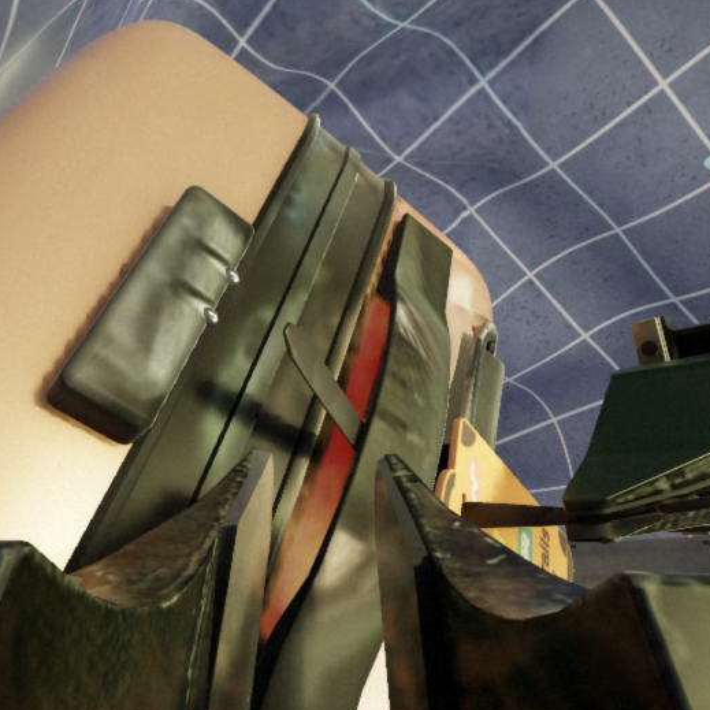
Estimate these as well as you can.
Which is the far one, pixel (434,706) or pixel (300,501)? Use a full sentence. Given pixel (434,706) and pixel (300,501), the farther one from the lens is pixel (300,501).
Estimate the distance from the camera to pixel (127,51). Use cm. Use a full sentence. The distance between the camera and pixel (127,51) comes out to 22.3 cm.
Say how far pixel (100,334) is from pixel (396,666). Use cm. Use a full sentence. Taking depth into account, pixel (100,334) and pixel (396,666) are 9.7 cm apart.
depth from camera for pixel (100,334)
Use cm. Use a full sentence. Pixel (100,334) is at a depth of 15.0 cm.
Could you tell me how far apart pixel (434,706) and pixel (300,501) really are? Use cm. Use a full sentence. The real-world distance between pixel (434,706) and pixel (300,501) is approximately 10.9 cm.
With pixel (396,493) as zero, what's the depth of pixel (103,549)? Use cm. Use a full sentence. How much farther pixel (103,549) is than pixel (396,493) from the camera: 3.1 cm.
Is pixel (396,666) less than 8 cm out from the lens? no
